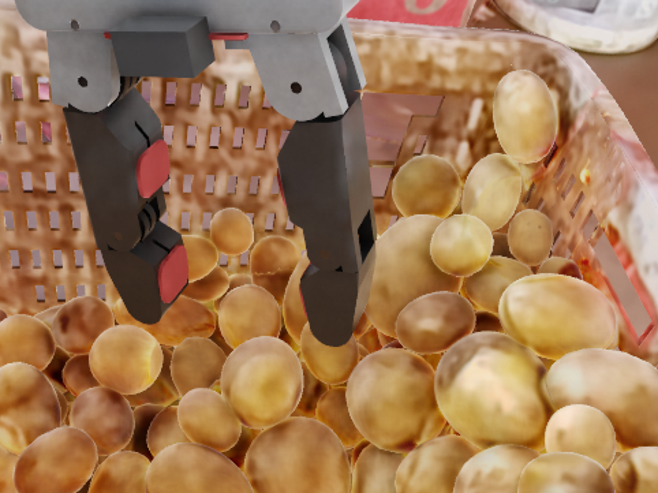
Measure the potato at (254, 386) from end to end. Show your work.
Actual size ≈ 5.6 cm
Edges: (228, 404), (298, 357)
Size in the image = √((298 − 228)² + (404 − 357)²) = 84 px
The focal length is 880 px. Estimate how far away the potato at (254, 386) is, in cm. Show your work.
Distance from the camera = focal length × actual size ÷ size in the image = 880 × 5.6 ÷ 84 = 58.7 cm
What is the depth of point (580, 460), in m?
0.40
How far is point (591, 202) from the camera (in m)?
0.55
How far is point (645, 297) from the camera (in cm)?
50.0
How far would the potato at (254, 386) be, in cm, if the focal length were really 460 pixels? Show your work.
Distance from the camera = focal length × actual size ÷ size in the image = 460 × 5.6 ÷ 84 = 30.7 cm
